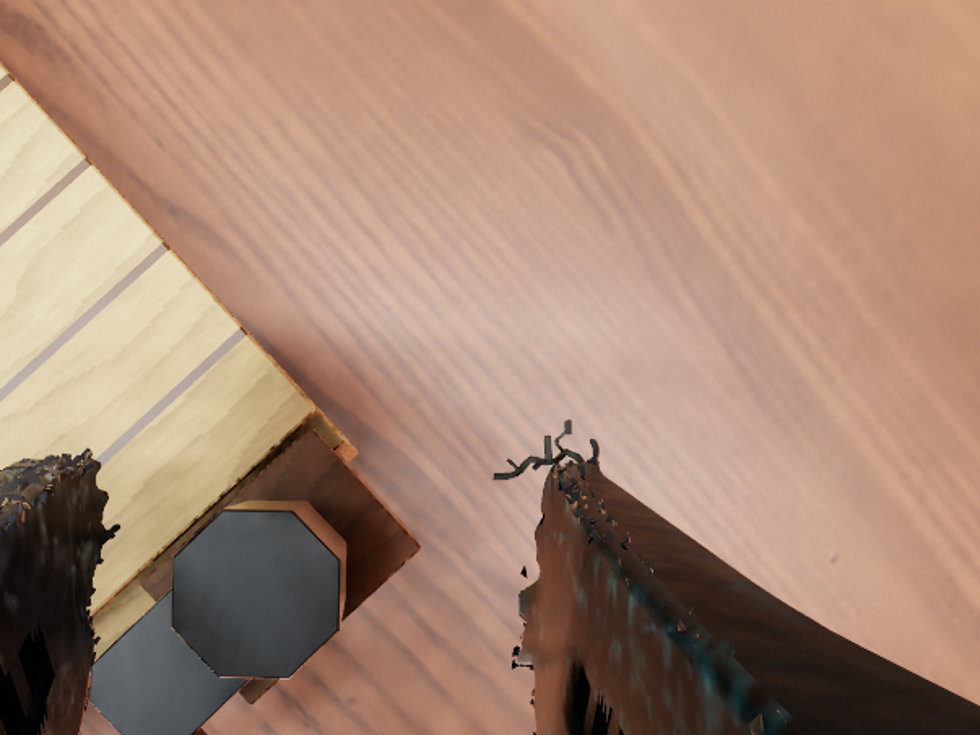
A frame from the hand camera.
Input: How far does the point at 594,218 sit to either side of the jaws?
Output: For the point at 594,218: 0.065 m right.
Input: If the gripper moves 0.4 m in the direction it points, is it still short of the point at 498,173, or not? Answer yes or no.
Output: no
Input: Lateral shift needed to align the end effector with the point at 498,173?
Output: 0.039 m right, roughly.
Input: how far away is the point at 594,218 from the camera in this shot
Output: It's 0.255 m away.
